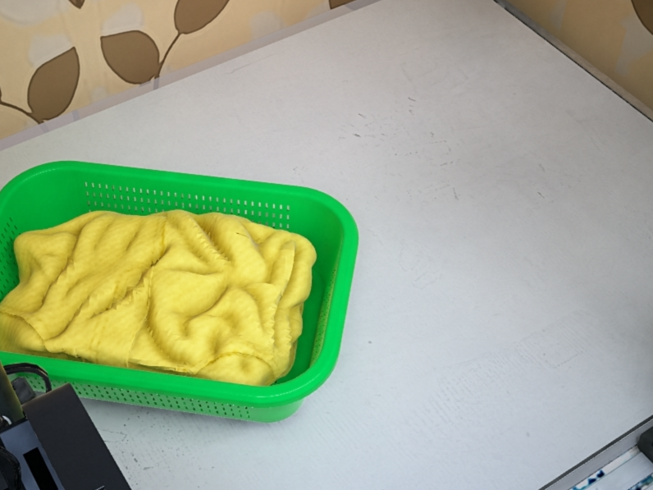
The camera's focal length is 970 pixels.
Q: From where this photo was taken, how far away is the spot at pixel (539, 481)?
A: Looks like 0.898 m.
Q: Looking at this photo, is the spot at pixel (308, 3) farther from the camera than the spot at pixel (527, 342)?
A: Yes.
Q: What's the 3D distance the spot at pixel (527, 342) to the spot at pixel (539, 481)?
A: About 0.158 m.
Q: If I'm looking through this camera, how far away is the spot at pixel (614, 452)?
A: Estimated at 0.917 m.
